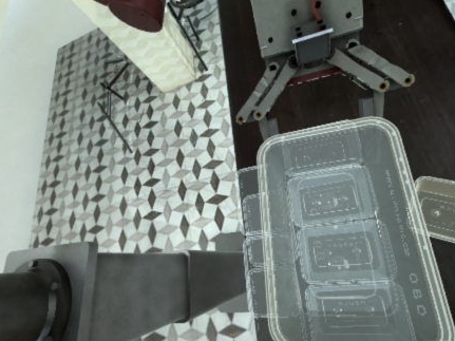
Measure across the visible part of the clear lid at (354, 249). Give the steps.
Real span: about 11.7 cm
Edges: (263, 268), (428, 235)
Span in the image = sqrt((428 - 263)^2 + (268 - 235)^2) = 168 px
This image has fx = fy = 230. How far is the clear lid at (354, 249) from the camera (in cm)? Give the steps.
Distance from the camera = focal length * real span / span in the image = 230 * 11.7 / 168 = 16.0 cm
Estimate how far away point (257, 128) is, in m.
0.639
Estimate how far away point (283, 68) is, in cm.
20.1
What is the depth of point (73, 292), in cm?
29.8
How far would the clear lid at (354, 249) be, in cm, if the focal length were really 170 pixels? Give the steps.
Distance from the camera = focal length * real span / span in the image = 170 * 11.7 / 168 = 11.8 cm
